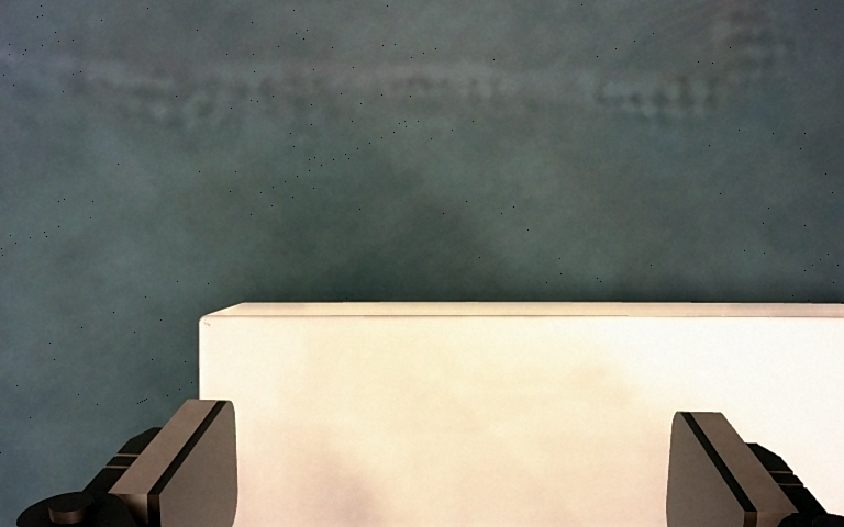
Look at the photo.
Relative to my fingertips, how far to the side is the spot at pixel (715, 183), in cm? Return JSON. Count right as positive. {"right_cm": 6.8}
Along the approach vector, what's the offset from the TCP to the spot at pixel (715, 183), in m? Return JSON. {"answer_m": 0.100}
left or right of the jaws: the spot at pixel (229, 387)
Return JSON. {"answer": "left"}
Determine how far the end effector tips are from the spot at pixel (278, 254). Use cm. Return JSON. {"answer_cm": 10.9}
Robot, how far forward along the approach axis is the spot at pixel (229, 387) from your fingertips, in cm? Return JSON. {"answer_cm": 5.6}
